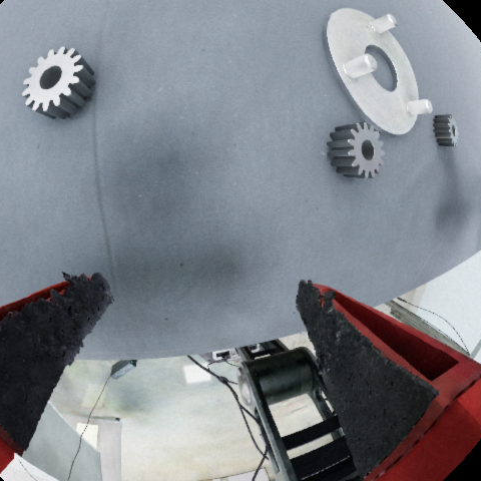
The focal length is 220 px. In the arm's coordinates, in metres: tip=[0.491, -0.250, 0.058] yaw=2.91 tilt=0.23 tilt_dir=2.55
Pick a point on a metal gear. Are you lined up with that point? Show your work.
Metal gear: at (70, 79)
Where the gripper would land: (185, 240)
Offset right in the picture ~ -0.065 m
Offset up in the picture ~ 0.102 m
Picture right, in the arm's axes = (cos(yaw), sin(yaw)) = (cos(2.91), sin(2.91)) = (-0.973, 0.230)
Picture up, in the arm's axes = (-sin(yaw), cos(yaw)) = (-0.230, -0.973)
Move = offset right * picture right + offset up * picture up = -0.065 * (-0.973, 0.230) + 0.102 * (-0.230, -0.973) = (0.040, -0.114) m
New position = tip + move = (0.491, -0.250) + (0.040, -0.114) = (0.531, -0.364) m
Length of the move = sqrt(0.040**2 + (-0.114)**2) = 0.121 m
Lined up (within 0.02 m)? 0.121 >= 0.02, so no
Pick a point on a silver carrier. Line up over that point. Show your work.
Silver carrier: at (341, 49)
Where the gripper would land: (185, 240)
Offset right in the picture ~ 0.120 m
Offset up in the picture ~ 0.156 m
Picture right, in the arm's axes = (cos(yaw), sin(yaw)) = (cos(2.91), sin(2.91)) = (-0.973, 0.230)
Picture up, in the arm's axes = (-sin(yaw), cos(yaw)) = (-0.230, -0.973)
Move = offset right * picture right + offset up * picture up = 0.120 * (-0.973, 0.230) + 0.156 * (-0.230, -0.973) = (-0.153, -0.124) m
New position = tip + move = (0.491, -0.250) + (-0.153, -0.124) = (0.338, -0.374) m
Length of the move = sqrt((-0.153)**2 + (-0.124)**2) = 0.197 m
Lined up before moving (within 0.02 m)? 0.197 >= 0.02, so no
